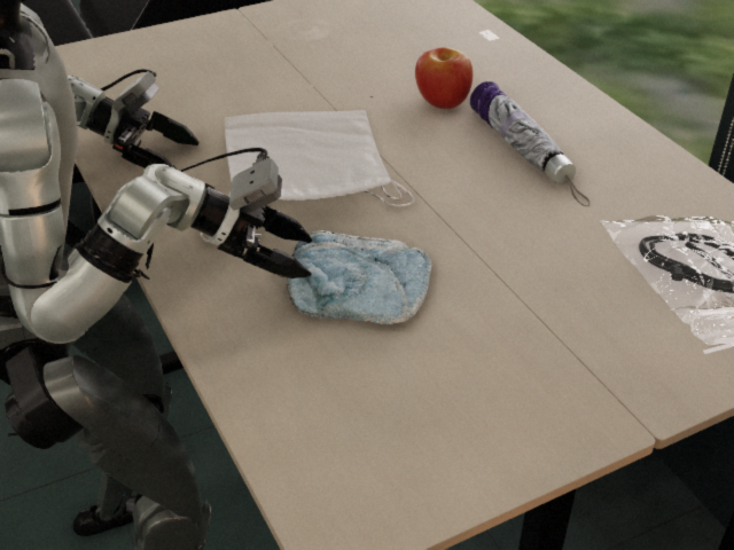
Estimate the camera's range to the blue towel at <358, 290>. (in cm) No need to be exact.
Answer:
112 cm.
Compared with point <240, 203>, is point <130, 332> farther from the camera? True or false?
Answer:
True.
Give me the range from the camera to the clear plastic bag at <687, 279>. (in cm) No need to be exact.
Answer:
115 cm.
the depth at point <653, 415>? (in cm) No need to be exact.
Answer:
102 cm.
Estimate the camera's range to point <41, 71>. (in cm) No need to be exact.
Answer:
102 cm.
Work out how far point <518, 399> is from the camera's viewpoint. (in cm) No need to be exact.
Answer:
104 cm.
